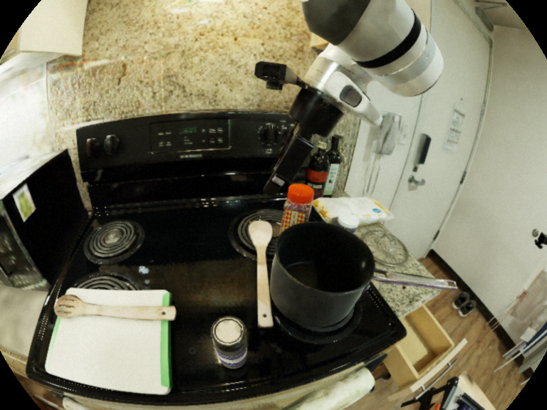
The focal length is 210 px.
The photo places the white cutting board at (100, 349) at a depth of 0.211 meters.
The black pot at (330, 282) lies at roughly 0.420 meters from the camera.
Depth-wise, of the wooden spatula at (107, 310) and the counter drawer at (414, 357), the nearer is the wooden spatula.
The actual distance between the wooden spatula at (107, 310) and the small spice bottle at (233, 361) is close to 0.250 meters.
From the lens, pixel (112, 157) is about 0.490 meters away.
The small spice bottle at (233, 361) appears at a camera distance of 0.237 meters.
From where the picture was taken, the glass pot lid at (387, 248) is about 0.605 meters away.
